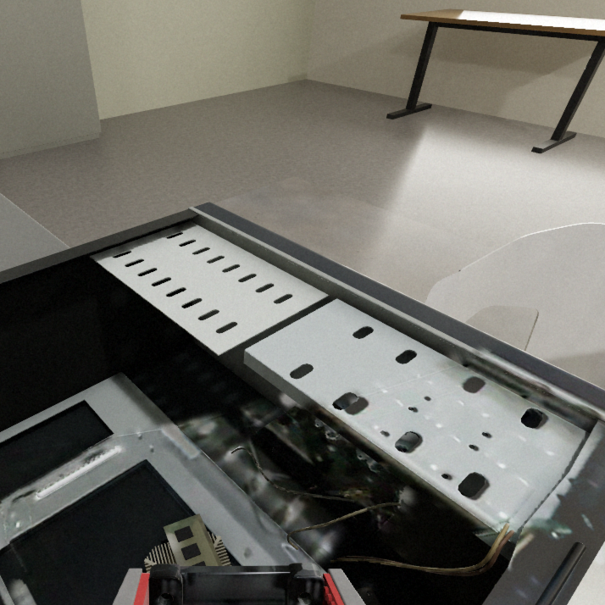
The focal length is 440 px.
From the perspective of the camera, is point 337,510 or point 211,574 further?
point 337,510

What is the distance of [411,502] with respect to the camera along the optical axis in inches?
13.12

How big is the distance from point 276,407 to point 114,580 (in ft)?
0.792

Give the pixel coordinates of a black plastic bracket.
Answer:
[274, 589]

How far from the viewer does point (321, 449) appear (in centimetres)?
36.2

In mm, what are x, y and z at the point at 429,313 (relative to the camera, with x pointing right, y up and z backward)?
(85, -15, -346)

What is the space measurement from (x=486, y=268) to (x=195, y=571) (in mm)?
712

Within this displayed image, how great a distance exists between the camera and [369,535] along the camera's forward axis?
35.5 centimetres

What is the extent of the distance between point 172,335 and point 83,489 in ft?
0.722

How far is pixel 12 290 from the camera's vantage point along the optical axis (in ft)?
1.110

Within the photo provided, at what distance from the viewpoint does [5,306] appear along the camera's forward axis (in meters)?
0.338

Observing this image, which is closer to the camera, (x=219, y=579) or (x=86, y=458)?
(x=219, y=579)

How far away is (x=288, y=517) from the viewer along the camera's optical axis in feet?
1.186

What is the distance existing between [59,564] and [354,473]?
0.826 feet

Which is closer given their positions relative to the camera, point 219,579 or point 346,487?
point 219,579

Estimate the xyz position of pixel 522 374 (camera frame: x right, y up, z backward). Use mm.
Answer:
(128, -50, -297)

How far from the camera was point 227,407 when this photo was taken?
0.461 m

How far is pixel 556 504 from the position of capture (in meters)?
0.219
